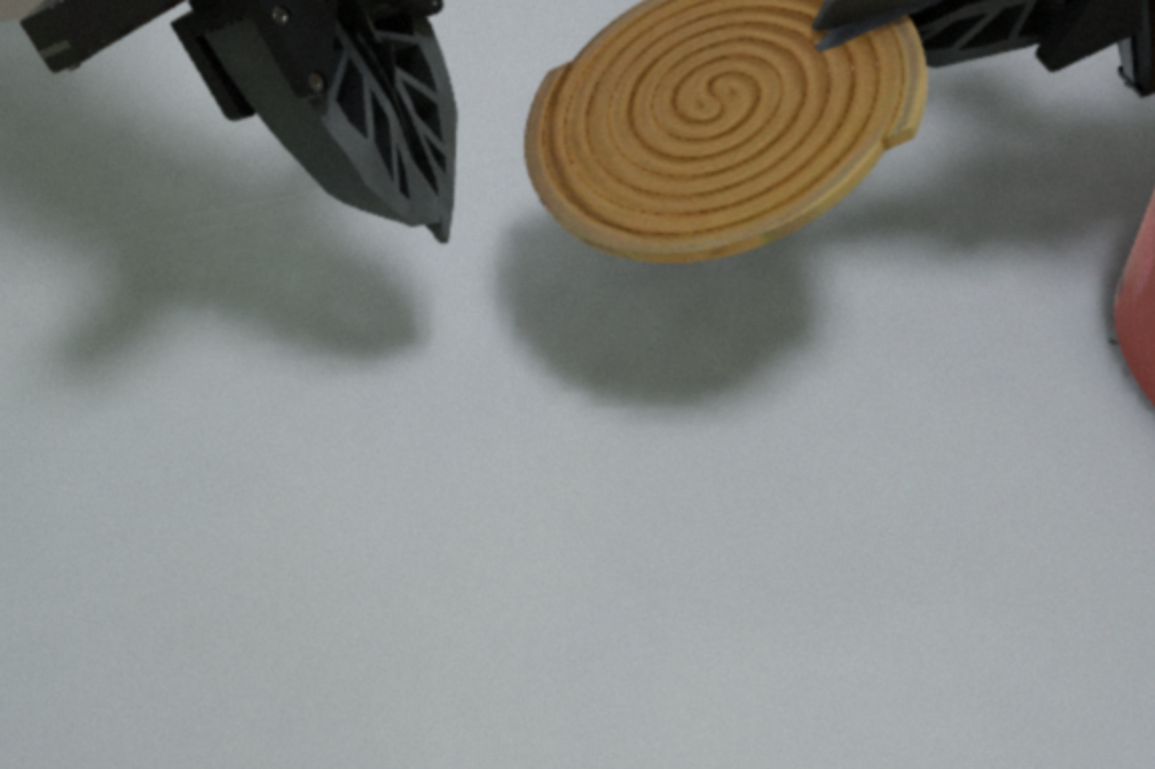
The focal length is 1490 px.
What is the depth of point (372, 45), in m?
0.41
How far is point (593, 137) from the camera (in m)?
0.45
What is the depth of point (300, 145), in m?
0.41
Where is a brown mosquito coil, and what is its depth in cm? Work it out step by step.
Position in the image: (730, 179)
Edges: (542, 203), (909, 20)
Size in pixels = sqrt((909 - 542)^2 + (203 - 20)^2) = 410 px
True size ≈ 12.0 cm
Distance = focal length * true size / size in pixels = 1490 * 12.0 / 410 = 43.6 cm
